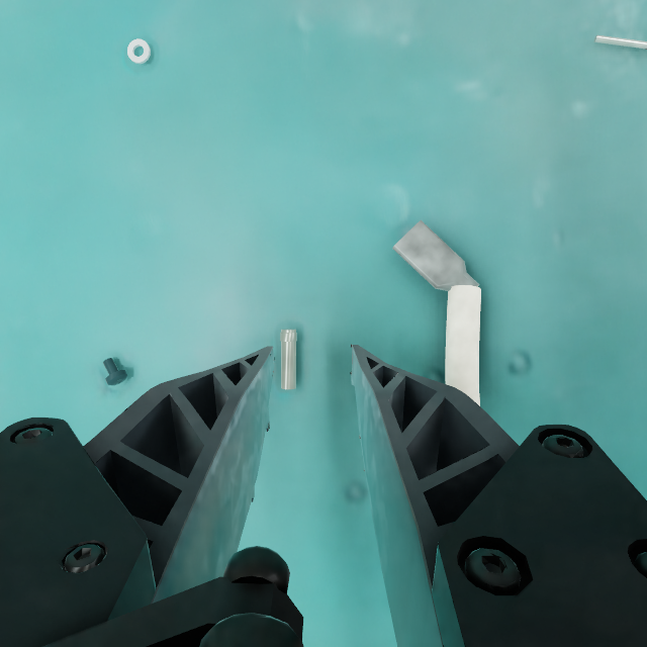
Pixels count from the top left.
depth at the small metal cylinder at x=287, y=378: 5.8 in
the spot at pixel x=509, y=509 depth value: 1.8 in
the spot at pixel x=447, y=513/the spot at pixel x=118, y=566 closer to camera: the spot at pixel x=118, y=566
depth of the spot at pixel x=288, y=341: 5.8 in
